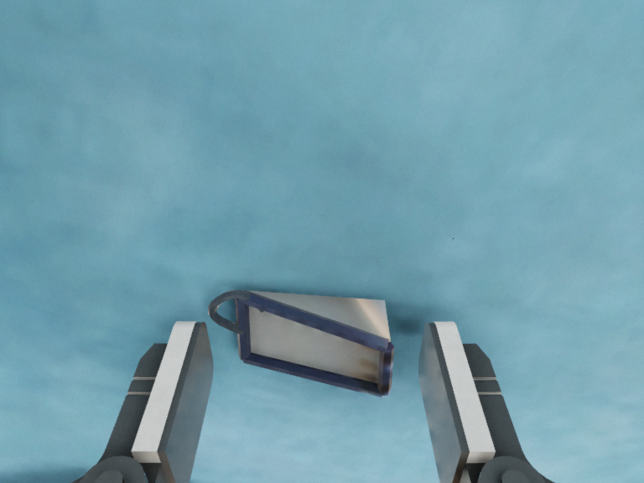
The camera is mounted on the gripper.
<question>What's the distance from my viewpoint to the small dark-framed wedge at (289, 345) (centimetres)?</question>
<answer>About 13.8 cm.</answer>
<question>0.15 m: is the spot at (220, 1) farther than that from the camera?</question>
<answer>No.</answer>
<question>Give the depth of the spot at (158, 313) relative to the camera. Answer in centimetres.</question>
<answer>About 13.9 cm.</answer>
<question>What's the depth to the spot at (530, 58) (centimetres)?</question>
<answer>About 9.7 cm.</answer>
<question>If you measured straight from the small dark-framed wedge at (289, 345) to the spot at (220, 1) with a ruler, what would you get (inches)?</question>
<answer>About 3.4 in.</answer>
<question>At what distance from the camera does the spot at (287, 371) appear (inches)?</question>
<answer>About 5.6 in.</answer>
